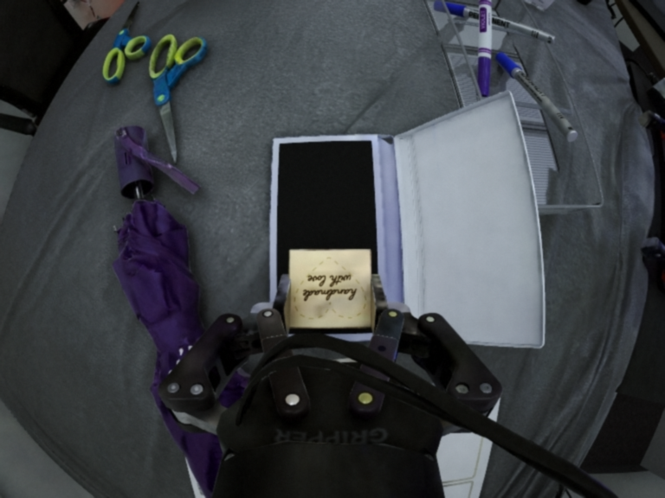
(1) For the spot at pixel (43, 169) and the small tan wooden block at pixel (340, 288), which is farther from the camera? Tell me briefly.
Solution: The farther one is the spot at pixel (43, 169).
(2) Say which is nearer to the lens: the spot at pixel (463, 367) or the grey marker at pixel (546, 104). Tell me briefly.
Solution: The spot at pixel (463, 367) is nearer the lens.
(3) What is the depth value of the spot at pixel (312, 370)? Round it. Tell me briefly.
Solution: I'd say 0.12 m.
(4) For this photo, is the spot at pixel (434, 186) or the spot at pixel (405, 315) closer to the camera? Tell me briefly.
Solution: The spot at pixel (405, 315) is closest.
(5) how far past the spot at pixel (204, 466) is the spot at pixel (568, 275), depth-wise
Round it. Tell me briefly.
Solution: Approximately 0.09 m.
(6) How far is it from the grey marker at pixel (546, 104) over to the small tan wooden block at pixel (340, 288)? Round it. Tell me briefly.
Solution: The distance is about 0.26 m.
